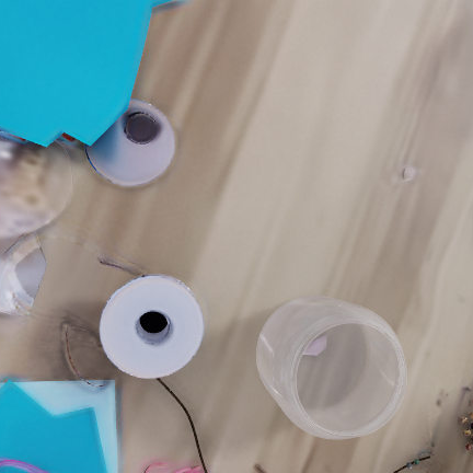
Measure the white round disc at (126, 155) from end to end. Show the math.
Physical span ≈ 5.7 cm
Edges: (104, 177), (166, 117)
Span in the image = √((166 - 104)² + (177 - 117)²) = 86 px
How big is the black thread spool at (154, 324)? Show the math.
Physical span ≈ 6.0 cm
Edges: (104, 350), (198, 303)
Span in the image = √((198 - 104)² + (350 - 303)²) = 105 px
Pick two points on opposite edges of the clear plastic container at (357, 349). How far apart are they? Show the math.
Physical span ≈ 7.8 cm
Edges: (279, 405), (388, 324)
Span in the image = √((388 - 279)² + (405 - 324)²) = 136 px
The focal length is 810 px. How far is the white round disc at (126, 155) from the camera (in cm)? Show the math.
Depth = focal length × physical span / span in the image = 810 × 5.7 / 86 = 53.7 cm
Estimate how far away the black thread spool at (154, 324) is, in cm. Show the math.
Depth = focal length × physical span / span in the image = 810 × 6.0 / 105 = 46.3 cm
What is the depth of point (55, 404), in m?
0.520
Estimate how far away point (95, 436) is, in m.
0.523
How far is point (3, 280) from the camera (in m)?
0.512
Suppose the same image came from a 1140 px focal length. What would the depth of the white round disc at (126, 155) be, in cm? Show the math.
Depth = focal length × physical span / span in the image = 1140 × 5.7 / 86 = 75.6 cm
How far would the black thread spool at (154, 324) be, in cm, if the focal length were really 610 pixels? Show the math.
Depth = focal length × physical span / span in the image = 610 × 6.0 / 105 = 34.9 cm
